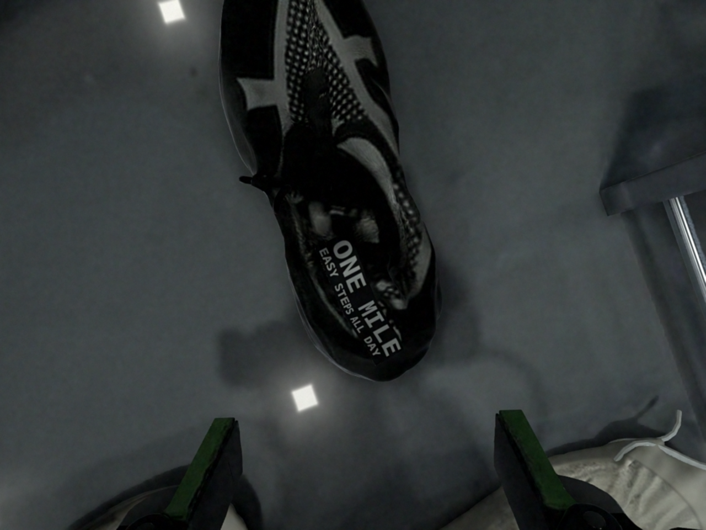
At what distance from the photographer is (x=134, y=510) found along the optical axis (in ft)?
0.355

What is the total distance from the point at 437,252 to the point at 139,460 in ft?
0.696

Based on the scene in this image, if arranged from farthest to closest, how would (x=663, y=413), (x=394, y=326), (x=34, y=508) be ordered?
(x=663, y=413)
(x=34, y=508)
(x=394, y=326)

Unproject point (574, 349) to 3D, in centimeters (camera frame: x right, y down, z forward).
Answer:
(13.8, 5.3, 25.5)

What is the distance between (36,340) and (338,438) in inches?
7.19

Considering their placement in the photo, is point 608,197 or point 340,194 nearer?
point 340,194

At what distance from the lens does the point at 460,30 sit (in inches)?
10.38

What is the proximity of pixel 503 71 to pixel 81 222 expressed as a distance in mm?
276

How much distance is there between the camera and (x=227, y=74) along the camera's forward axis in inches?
8.85

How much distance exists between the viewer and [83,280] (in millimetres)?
237

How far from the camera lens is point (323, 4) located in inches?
8.76

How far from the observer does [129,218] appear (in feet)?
0.790

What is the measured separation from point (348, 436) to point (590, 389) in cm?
15.3

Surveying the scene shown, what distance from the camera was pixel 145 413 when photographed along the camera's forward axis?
234 mm

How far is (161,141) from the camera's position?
245 millimetres

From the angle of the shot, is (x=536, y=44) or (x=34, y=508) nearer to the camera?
(x=34, y=508)

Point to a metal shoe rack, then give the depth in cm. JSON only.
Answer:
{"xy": [658, 186], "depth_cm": 21.9}

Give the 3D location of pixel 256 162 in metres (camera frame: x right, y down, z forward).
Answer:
(-0.052, -0.055, 0.219)
